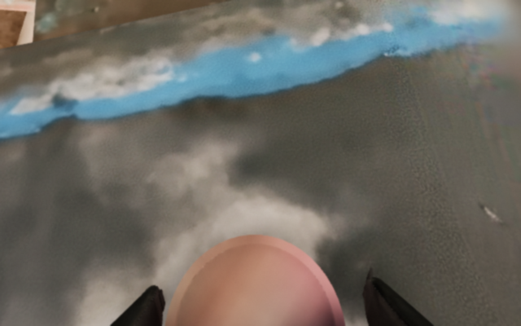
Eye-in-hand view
fingertips to the point at (363, 183)	0.07 m.
TCP line-up move for the point at (273, 44)	0.01 m to the right, 0.09 m up.
tool tip to the point at (197, 87) along axis	0.08 m.
